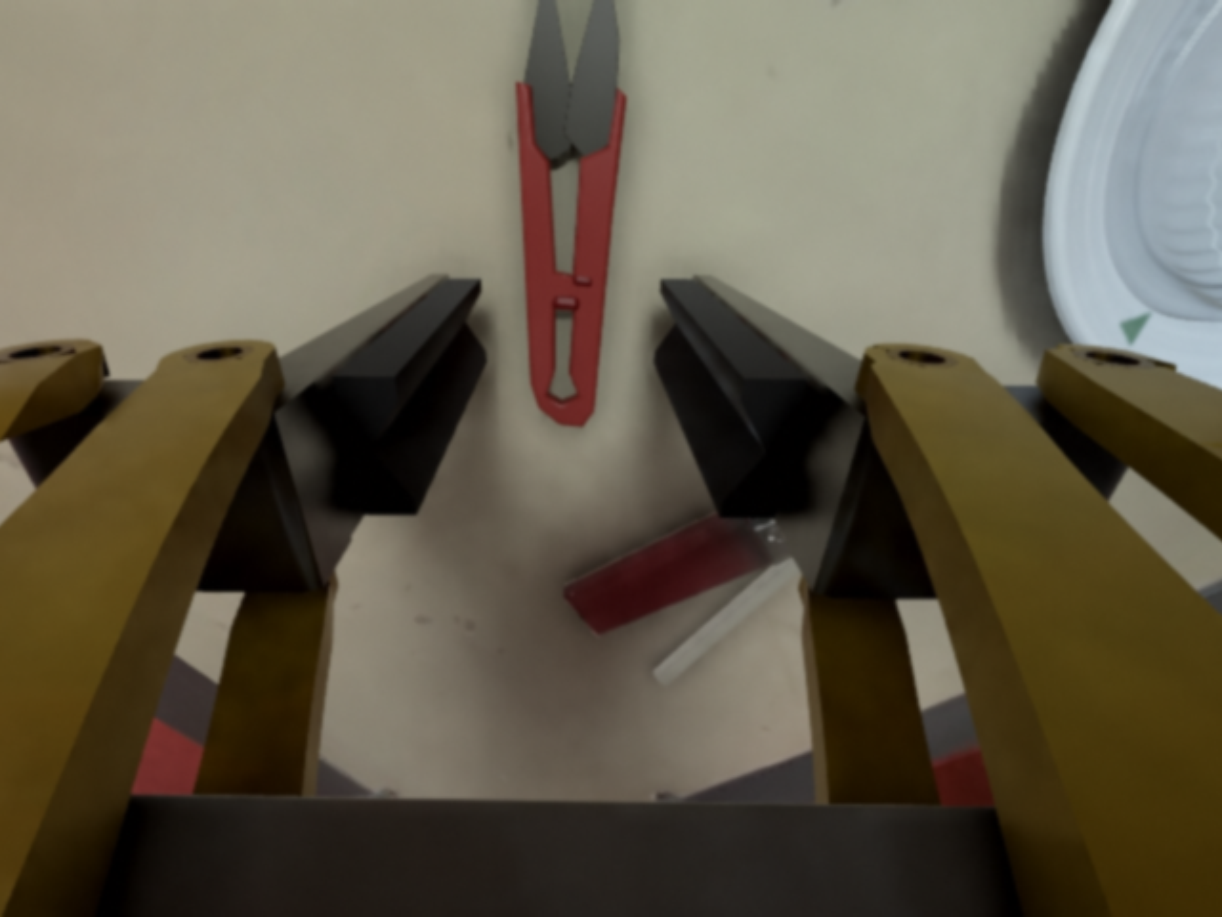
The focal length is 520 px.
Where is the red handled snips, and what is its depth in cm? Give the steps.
Position in the image: (560, 104)
Opposite edges: (521, 213), (612, 213)
Span in the image = 612 - 521 = 91 px
True span ≈ 2.2 cm
Depth = focal length × true span / span in the image = 520 × 2.2 / 91 = 12.6 cm
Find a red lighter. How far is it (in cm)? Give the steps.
Position in the image: (598, 597)
Opposite edges: (662, 539), (687, 599)
Span in the image = √((687 - 662)² + (599 - 539)²) = 65 px
True span ≈ 2.2 cm
Depth = focal length × true span / span in the image = 520 × 2.2 / 65 = 17.6 cm
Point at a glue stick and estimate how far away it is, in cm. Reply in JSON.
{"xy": [785, 574], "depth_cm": 17.3}
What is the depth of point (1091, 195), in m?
0.121
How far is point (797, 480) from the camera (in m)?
0.065
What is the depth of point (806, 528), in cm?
6.2
